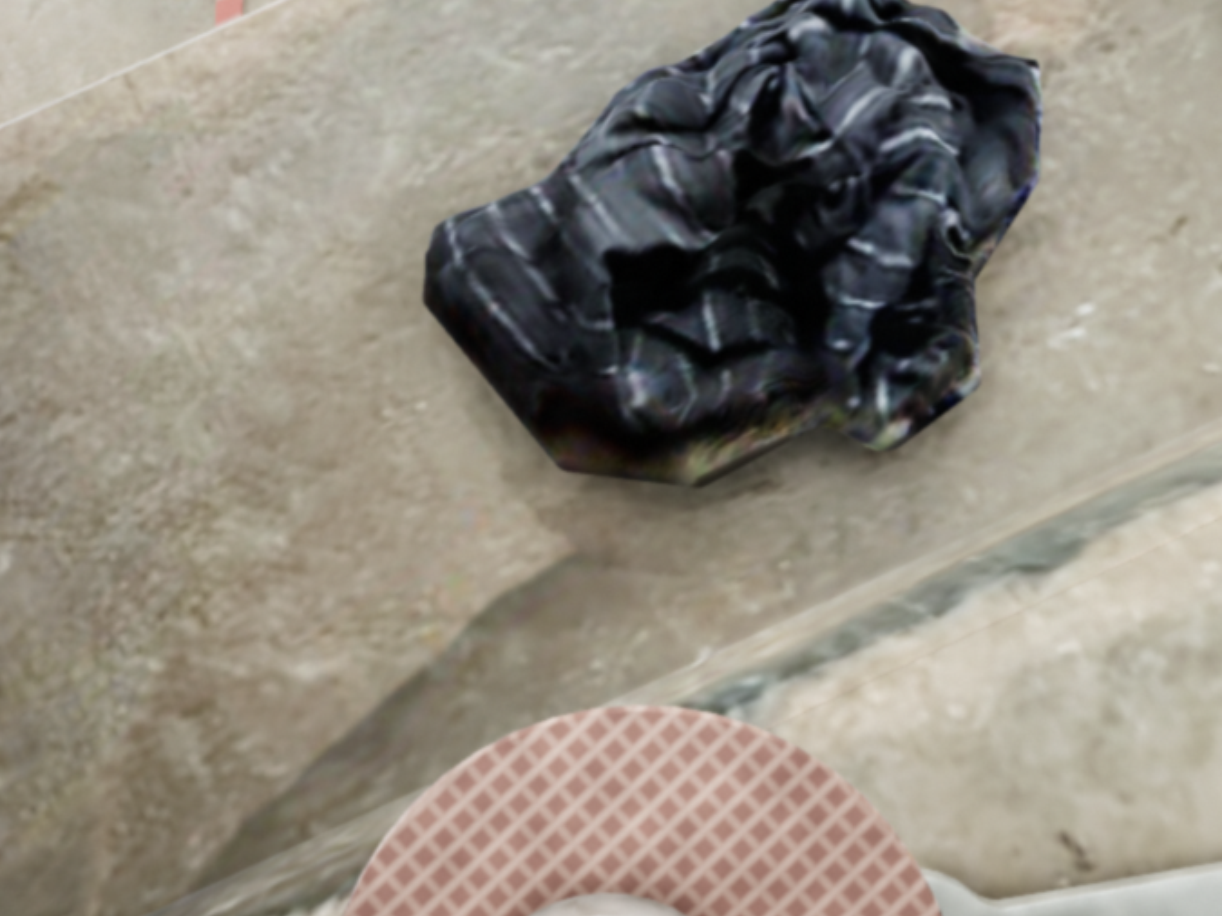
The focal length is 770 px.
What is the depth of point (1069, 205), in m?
0.240
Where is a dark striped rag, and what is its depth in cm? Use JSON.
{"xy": [788, 171], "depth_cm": 19.6}
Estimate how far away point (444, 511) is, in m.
0.237
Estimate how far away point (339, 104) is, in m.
0.250
